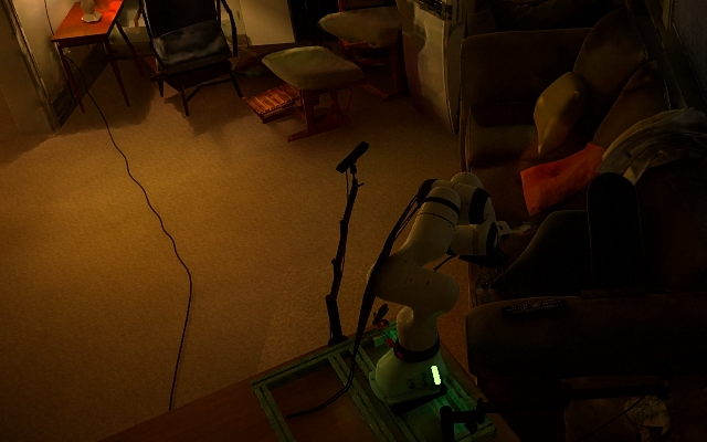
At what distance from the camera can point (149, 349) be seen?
3883 mm

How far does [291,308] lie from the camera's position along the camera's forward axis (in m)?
3.977

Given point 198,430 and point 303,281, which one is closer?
point 198,430

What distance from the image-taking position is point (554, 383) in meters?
2.892

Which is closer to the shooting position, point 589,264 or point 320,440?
point 320,440

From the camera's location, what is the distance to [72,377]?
12.487 feet

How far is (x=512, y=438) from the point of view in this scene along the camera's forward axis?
2340 mm

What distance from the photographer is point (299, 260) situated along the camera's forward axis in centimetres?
425.8

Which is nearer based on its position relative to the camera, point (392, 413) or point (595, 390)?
point (595, 390)

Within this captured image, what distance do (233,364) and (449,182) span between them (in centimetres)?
167.0

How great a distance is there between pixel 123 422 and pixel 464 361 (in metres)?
1.431

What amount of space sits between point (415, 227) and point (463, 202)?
18.0cm

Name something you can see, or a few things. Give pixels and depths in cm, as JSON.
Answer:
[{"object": "dark cushion", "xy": [611, 214], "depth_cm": 281.6}, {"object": "black remote control", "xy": [561, 306], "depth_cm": 267.2}, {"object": "orange cushion", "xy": [549, 189], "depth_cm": 344.5}, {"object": "yellow pillow", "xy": [563, 108], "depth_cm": 364.0}]

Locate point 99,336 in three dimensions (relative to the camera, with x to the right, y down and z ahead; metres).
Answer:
(-1.178, 0.536, 4.001)

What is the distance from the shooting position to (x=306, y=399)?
253.4 cm

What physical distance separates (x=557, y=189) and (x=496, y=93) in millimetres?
964

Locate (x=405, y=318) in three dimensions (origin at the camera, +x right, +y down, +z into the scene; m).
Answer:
(0.142, 0.264, 2.329)

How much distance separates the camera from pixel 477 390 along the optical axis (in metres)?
2.484
